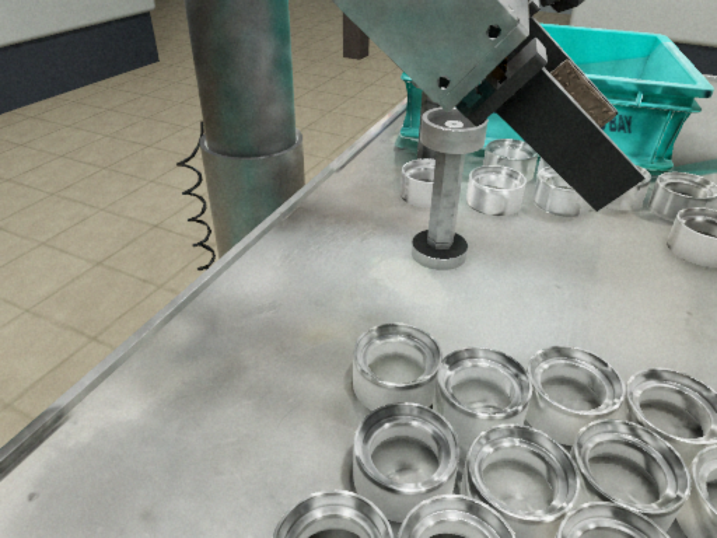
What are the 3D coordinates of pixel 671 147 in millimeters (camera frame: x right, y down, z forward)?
(459, -178, 810)

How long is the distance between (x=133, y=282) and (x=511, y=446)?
5.920ft

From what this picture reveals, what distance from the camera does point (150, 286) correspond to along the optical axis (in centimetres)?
193.6

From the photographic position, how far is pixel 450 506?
1.154 feet

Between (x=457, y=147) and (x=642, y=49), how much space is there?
666mm

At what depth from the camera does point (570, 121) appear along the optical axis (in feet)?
0.81

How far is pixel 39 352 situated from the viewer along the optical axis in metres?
1.67

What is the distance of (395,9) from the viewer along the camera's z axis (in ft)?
0.70

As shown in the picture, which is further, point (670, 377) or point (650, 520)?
point (670, 377)

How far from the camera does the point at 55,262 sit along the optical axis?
204.5 centimetres

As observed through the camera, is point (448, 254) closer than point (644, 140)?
Yes

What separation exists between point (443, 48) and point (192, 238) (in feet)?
6.85

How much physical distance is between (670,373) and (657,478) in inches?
3.74

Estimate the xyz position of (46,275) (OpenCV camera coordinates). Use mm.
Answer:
(-1119, 23, 1981)

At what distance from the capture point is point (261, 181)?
0.81 metres

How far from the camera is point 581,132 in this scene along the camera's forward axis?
24.9 cm

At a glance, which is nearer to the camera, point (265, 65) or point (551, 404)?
point (551, 404)

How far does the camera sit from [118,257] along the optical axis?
2.08m

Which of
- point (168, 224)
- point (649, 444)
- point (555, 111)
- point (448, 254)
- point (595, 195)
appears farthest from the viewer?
point (168, 224)

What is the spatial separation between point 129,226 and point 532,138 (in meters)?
2.25

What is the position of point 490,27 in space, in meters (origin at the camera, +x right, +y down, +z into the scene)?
(0.050, -0.092, 0.210)

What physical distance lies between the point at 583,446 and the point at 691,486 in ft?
0.23

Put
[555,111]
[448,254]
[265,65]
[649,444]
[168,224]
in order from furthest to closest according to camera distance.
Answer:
[168,224] → [265,65] → [448,254] → [649,444] → [555,111]
